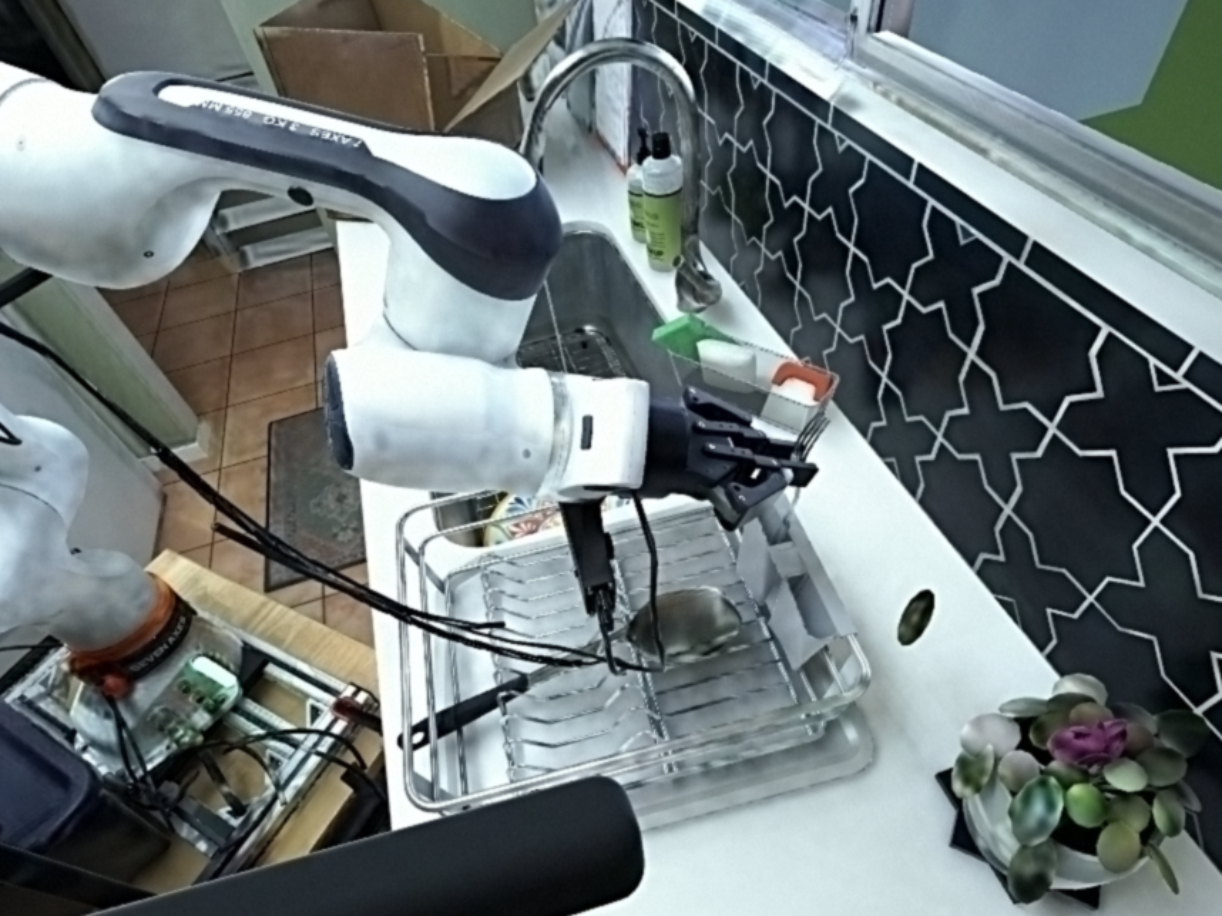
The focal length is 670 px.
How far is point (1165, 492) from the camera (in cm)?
47.5
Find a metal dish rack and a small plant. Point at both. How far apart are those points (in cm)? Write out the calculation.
Metal dish rack: pixel (433, 795), depth: about 54.7 cm
Small plant: pixel (1081, 797), depth: about 44.1 cm
Difference in the image plane: about 45.5 cm
Depth difference = 54.7 - 44.1 = 10.6 cm
Distance = sqrt(difference in the image plane^2 + depth difference^2) = sqrt(45.5^2 + 10.6^2) = 46.7 cm
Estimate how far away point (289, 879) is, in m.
0.183
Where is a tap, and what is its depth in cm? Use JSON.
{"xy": [611, 49], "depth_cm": 77.9}
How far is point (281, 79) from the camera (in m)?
1.207
